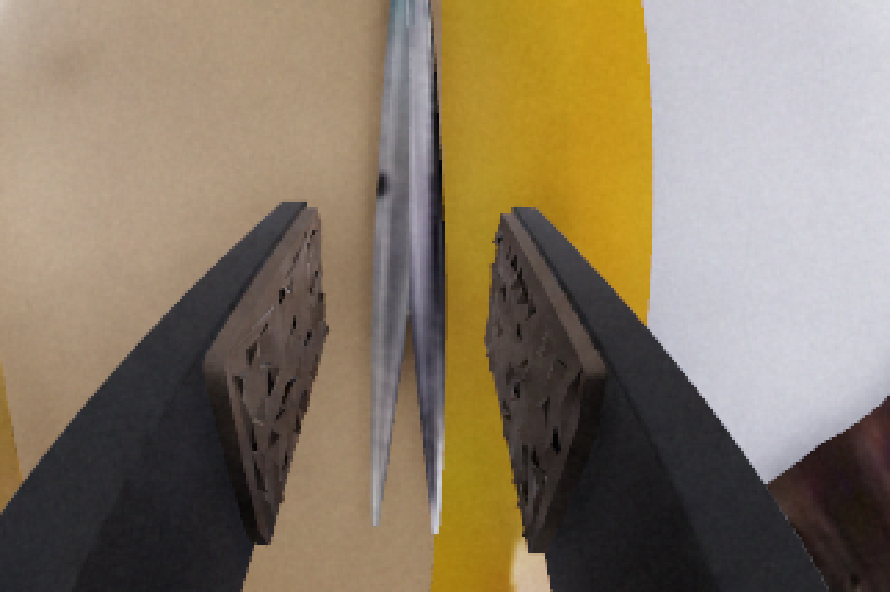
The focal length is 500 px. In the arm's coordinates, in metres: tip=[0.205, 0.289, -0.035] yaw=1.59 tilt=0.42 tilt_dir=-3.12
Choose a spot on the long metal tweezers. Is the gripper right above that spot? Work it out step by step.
Long metal tweezers: pixel (407, 258)
Where the gripper would land: (407, 279)
Error right in the picture ≈ -0.001 m
Error up in the picture ≈ 0.004 m
Picture right, in the arm's axes = (cos(yaw), sin(yaw)) = (cos(1.59), sin(1.59)) = (-0.019, 1.000)
Picture up, in the arm's axes = (-sin(yaw), cos(yaw)) = (-1.000, -0.019)
Move = error right * picture right + error up * picture up = -0.001 * (-0.019, 1.000) + 0.004 * (-1.000, -0.019) = (-0.004, -0.001) m
Target = tip + move = (0.205, 0.289) + (-0.004, -0.001) = (0.201, 0.288) m
Distance to move = sqrt((-0.004)^2 + (-0.001)^2) = 0.004 m
Lined up (within 0.02 m)? 0.004 < 0.02, so yes
